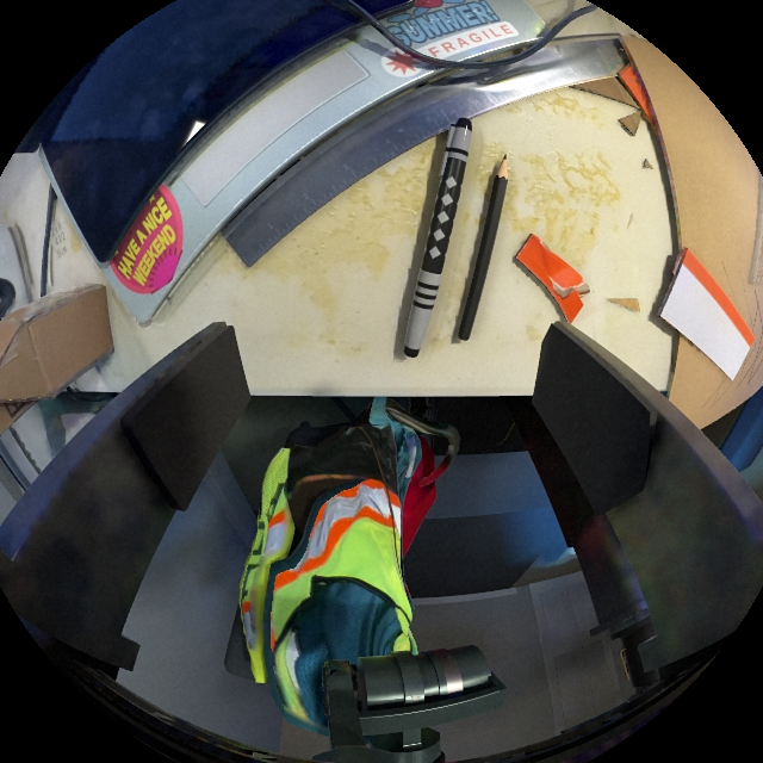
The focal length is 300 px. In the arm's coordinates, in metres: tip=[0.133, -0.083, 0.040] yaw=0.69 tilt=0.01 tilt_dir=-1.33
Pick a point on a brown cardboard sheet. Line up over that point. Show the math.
Brown cardboard sheet: at (709, 402)
Going straight down, the gripper lands at: (390, 278)
Offset right in the image ~ 0.362 m
Offset up in the image ~ -0.089 m
Image right, in the arm's axes = (cos(yaw), sin(yaw)) = (cos(0.69), sin(0.69)) = (0.771, 0.637)
Image up, in the arm's axes = (-sin(yaw), cos(yaw)) = (-0.637, 0.771)
Move = offset right * image right + offset up * image up = 0.362 * (0.771, 0.637) + (-0.089) * (-0.637, 0.771) = (0.336, 0.162) m
Goal = tip + move = (0.133, -0.083) + (0.336, 0.162) = (0.469, 0.079) m
Distance to move = sqrt(0.336**2 + 0.162**2) = 0.373 m
Lined up to begin with (within 0.02 m)? 0.373 >= 0.02, so no
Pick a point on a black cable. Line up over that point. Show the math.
Black cable: at (410, 50)
Going straight down, the gripper lands at: (390, 278)
Offset right in the image ~ 0.011 m
Offset up in the image ~ 0.125 m
Image right, in the arm's axes = (cos(yaw), sin(yaw)) = (cos(0.69), sin(0.69)) = (0.771, 0.637)
Image up, in the arm's axes = (-sin(yaw), cos(yaw)) = (-0.637, 0.771)
Move = offset right * image right + offset up * image up = 0.011 * (0.771, 0.637) + 0.125 * (-0.637, 0.771) = (-0.071, 0.103) m
Goal = tip + move = (0.133, -0.083) + (-0.071, 0.103) = (0.062, 0.020) m
Distance to move = sqrt((-0.071)**2 + 0.103**2) = 0.125 m
Lined up to begin with (within 0.02 m)? 0.125 >= 0.02, so no
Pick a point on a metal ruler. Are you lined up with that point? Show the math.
Metal ruler: at (467, 91)
Going straight down, the gripper lands at: (390, 278)
Offset right in the image ~ 0.042 m
Offset up in the image ~ 0.111 m
Image right, in the arm's axes = (cos(yaw), sin(yaw)) = (cos(0.69), sin(0.69)) = (0.771, 0.637)
Image up, in the arm's axes = (-sin(yaw), cos(yaw)) = (-0.637, 0.771)
Move = offset right * image right + offset up * image up = 0.042 * (0.771, 0.637) + 0.111 * (-0.637, 0.771) = (-0.038, 0.112) m
Goal = tip + move = (0.133, -0.083) + (-0.038, 0.112) = (0.095, 0.029) m
Distance to move = sqrt((-0.038)**2 + 0.112**2) = 0.118 m
Lined up (within 0.02 m)? 0.118 >= 0.02, so no
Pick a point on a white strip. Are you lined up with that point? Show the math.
White strip: at (711, 306)
Going straight down, the gripper lands at: (390, 278)
Offset right in the image ~ 0.274 m
Offset up in the image ~ 0.014 m (measured parallel to the ground, though from here the point appears below the landing spot)
Image right, in the arm's axes = (cos(yaw), sin(yaw)) = (cos(0.69), sin(0.69)) = (0.771, 0.637)
Image up, in the arm's axes = (-sin(yaw), cos(yaw)) = (-0.637, 0.771)
Move = offset right * image right + offset up * image up = 0.274 * (0.771, 0.637) + 0.014 * (-0.637, 0.771) = (0.202, 0.185) m
Goal = tip + move = (0.133, -0.083) + (0.202, 0.185) = (0.335, 0.102) m
Distance to move = sqrt(0.202**2 + 0.185**2) = 0.274 m
Lined up (within 0.02 m)? 0.274 >= 0.02, so no
